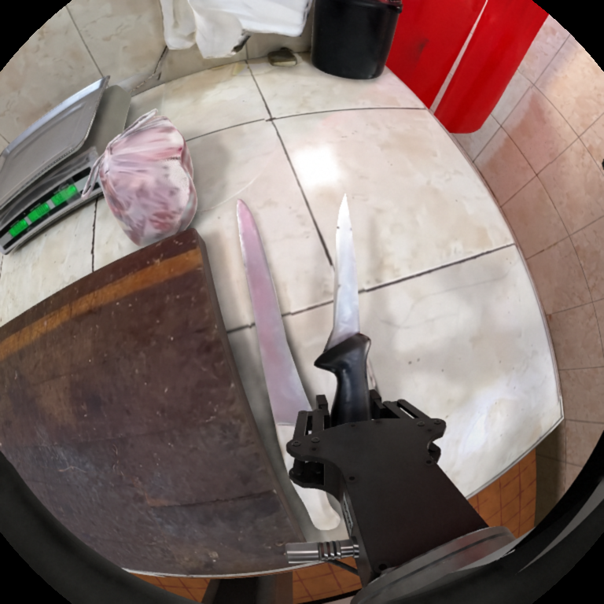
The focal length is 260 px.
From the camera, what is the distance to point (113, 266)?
25.4cm

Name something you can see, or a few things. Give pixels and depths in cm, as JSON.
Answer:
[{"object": "steel scale tray", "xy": [77, 114], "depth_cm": 24.8}, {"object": "small knife", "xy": [343, 344], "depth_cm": 18.7}, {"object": "long knife", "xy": [277, 351], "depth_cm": 26.7}, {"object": "dark sponge", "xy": [280, 58], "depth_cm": 38.2}]

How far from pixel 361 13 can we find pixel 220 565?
2.699 ft

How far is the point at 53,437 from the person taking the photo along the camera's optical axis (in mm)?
200

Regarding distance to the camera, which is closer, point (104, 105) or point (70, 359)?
point (70, 359)

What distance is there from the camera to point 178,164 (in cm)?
24.8

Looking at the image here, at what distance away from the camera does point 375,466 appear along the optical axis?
9.6 cm

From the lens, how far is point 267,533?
197 mm

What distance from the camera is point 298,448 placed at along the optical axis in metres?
0.116

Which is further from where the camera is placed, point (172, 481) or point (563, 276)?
point (563, 276)

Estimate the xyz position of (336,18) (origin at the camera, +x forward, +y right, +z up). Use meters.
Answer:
(0.262, 0.060, 0.500)

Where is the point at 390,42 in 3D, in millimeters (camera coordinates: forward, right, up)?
(313, 175, 513)

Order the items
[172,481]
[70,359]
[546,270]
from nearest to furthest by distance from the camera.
[172,481] → [70,359] → [546,270]

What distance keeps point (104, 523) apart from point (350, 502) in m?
0.359

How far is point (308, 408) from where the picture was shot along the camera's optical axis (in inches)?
9.87

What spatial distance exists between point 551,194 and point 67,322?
1602 mm

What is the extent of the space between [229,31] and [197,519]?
686 millimetres

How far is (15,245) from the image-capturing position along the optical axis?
269 mm
